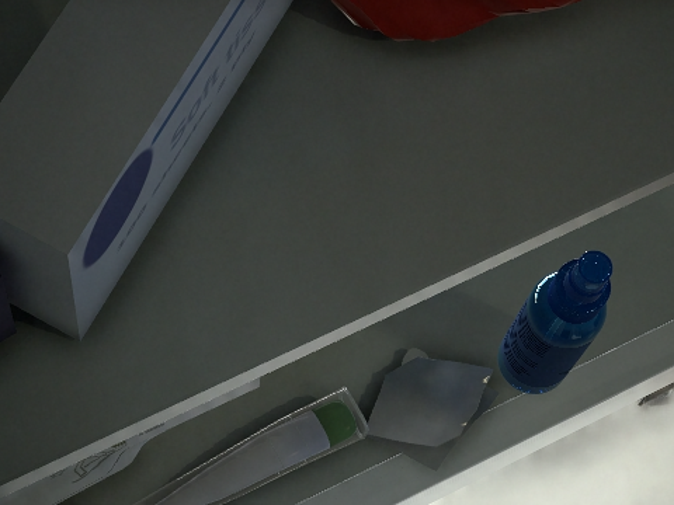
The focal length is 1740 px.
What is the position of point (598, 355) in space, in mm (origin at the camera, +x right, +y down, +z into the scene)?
(116, 46, 774)

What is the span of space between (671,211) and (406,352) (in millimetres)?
143

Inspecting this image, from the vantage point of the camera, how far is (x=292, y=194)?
1.687 ft

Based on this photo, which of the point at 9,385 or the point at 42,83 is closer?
the point at 42,83

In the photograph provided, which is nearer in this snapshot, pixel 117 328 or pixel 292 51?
pixel 117 328

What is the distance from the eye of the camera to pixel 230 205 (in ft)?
1.677

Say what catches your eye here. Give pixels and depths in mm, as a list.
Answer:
- blue spray bottle [527, 354]: 721 mm

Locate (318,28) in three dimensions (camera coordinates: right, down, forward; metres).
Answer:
(-0.006, -0.068, 0.533)

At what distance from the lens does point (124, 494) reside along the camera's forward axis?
0.733 m

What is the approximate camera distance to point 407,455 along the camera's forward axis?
749 millimetres

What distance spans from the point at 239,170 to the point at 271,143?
1.3 centimetres

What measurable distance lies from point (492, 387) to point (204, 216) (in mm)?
285

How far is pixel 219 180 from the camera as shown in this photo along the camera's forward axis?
514mm

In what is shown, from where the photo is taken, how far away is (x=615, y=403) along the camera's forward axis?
0.796m

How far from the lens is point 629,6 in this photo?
0.546 metres

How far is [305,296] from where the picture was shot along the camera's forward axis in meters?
0.504

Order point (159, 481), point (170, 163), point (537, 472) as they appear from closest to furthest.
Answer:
1. point (170, 163)
2. point (159, 481)
3. point (537, 472)

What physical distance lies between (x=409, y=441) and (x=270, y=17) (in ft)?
0.925
